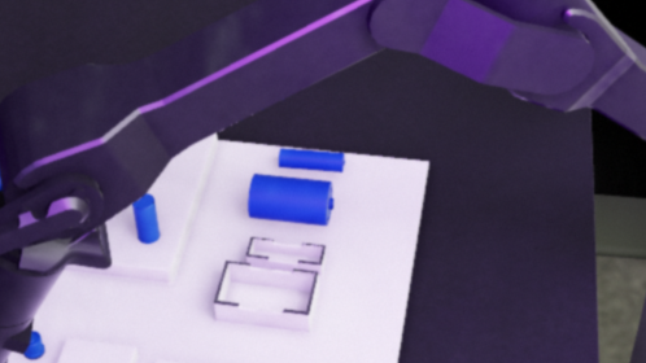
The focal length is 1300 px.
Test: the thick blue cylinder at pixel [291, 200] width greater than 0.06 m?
No
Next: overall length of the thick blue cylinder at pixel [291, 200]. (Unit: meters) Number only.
0.061
